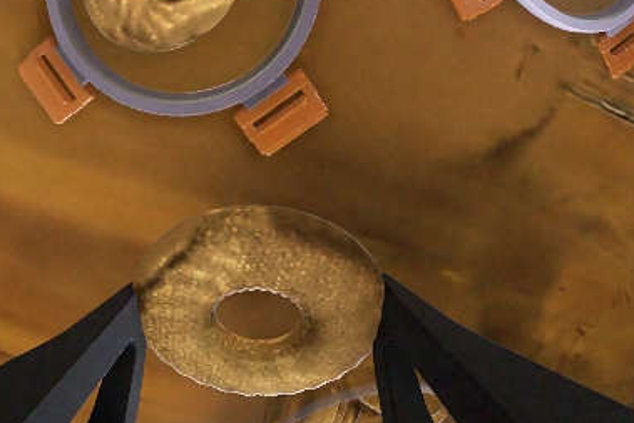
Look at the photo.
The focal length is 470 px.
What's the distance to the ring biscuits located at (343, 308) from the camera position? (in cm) Estimated at 10.0 cm.
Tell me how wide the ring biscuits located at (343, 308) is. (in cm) I'd put it at 5.6 cm.
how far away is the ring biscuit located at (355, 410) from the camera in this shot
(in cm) About 19.3 cm from the camera.
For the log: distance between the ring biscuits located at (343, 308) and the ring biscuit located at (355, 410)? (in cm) About 12.6 cm, straight-line.
